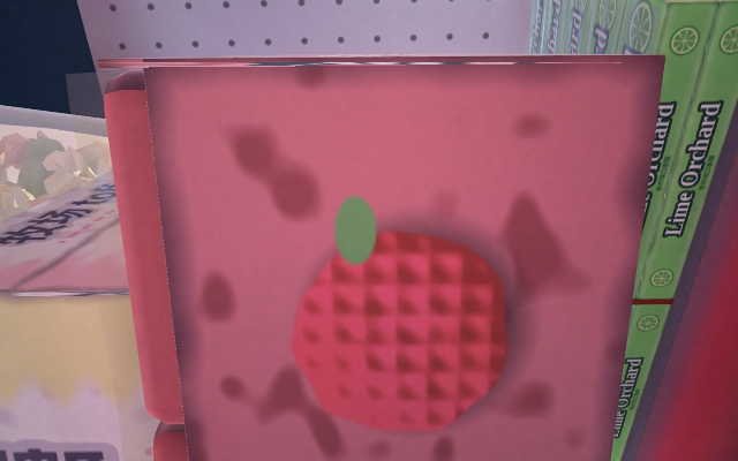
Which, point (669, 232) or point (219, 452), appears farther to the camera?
point (669, 232)

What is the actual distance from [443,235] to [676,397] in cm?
15.7

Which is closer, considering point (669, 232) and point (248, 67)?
point (248, 67)

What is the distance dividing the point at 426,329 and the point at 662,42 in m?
0.103

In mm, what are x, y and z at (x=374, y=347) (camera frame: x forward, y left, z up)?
(45, 0, -9)

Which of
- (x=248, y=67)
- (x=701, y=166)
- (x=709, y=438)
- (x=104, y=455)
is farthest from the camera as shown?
(x=709, y=438)

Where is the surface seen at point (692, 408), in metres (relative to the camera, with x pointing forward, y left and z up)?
(0.166, -0.092, -0.051)

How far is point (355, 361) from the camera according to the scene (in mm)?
45

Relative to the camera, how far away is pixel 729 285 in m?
0.144

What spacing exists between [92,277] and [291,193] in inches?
1.56

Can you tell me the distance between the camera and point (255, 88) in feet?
0.129

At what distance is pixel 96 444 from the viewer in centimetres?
7.1

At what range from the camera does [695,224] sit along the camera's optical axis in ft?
0.464

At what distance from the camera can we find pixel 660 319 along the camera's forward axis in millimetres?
158

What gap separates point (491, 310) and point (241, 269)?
0.019m

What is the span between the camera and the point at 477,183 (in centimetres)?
4.1

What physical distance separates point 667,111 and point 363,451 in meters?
0.111

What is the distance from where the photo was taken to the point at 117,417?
0.070 m

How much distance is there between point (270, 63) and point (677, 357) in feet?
0.526

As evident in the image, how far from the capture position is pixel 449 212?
4.2 centimetres

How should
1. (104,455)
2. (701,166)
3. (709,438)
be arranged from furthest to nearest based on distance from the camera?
(709,438)
(701,166)
(104,455)

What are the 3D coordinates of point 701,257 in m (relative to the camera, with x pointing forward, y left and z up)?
(0.146, -0.083, -0.007)

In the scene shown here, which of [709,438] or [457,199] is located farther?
[709,438]
